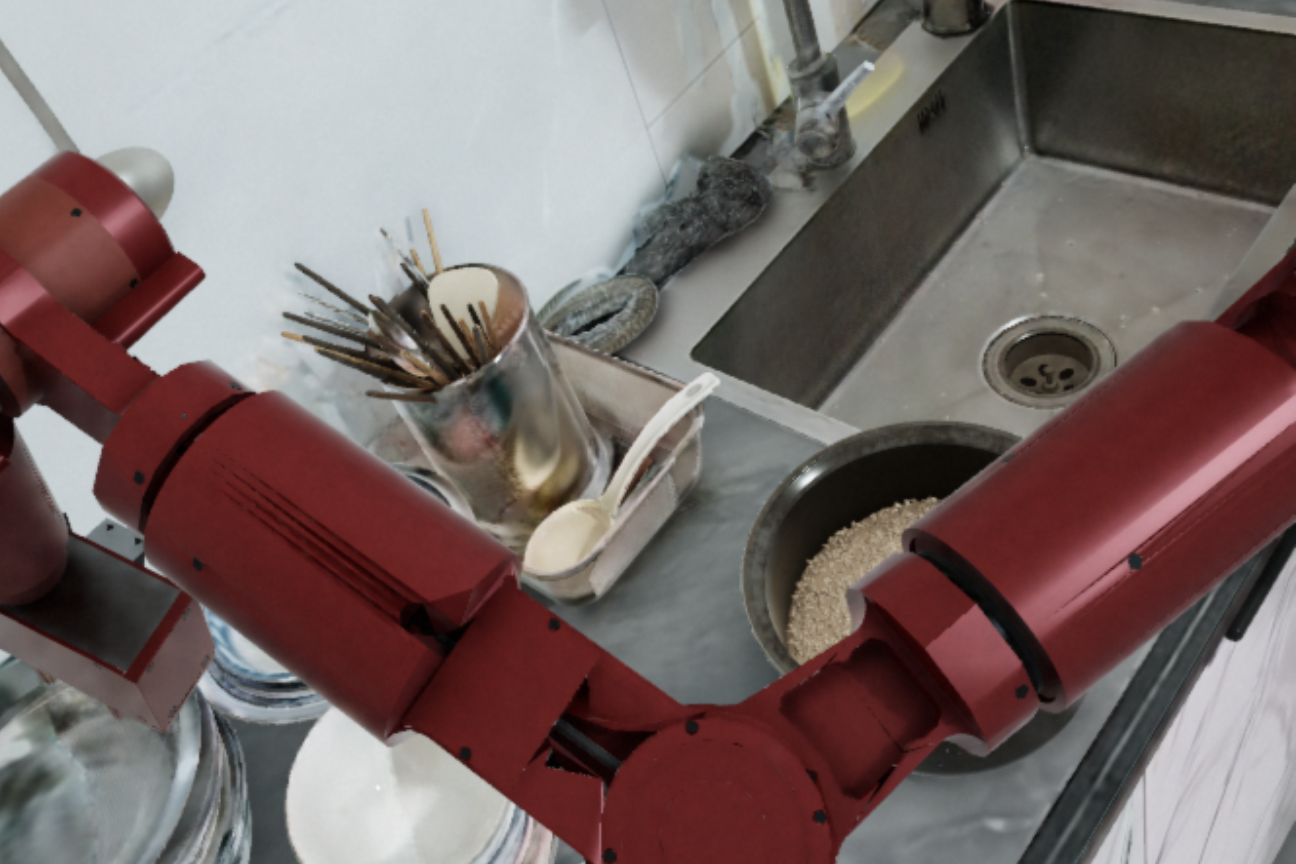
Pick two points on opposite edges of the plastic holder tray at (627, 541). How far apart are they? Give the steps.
Actual size ≈ 15.3 cm
Edges: (546, 595), (700, 452)
Apparent size = √((700 − 546)² + (595 − 452)²) = 210 px
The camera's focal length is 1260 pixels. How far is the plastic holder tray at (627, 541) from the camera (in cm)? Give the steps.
Distance from the camera = focal length × actual size / apparent size = 1260 × 15.3 / 210 = 91.8 cm
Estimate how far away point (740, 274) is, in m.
1.088
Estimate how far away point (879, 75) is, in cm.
121.7
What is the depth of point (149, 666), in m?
0.508
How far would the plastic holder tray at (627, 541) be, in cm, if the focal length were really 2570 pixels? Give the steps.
Distance from the camera = focal length × actual size / apparent size = 2570 × 15.3 / 210 = 187.2 cm
